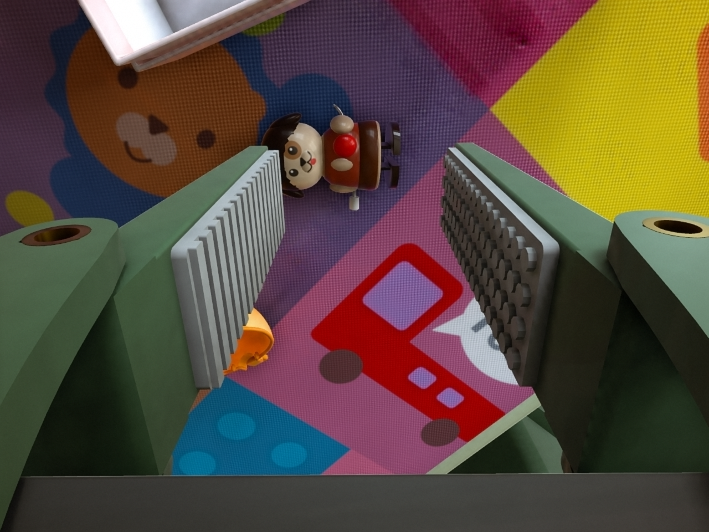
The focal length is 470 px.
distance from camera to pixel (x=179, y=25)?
18.3 cm
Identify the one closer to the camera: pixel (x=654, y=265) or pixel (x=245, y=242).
pixel (x=654, y=265)
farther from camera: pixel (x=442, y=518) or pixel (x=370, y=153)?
pixel (x=370, y=153)
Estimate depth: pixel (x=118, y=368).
4.6 cm
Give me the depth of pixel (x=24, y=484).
2.4 cm
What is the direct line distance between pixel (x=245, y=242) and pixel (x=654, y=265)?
6.3 cm
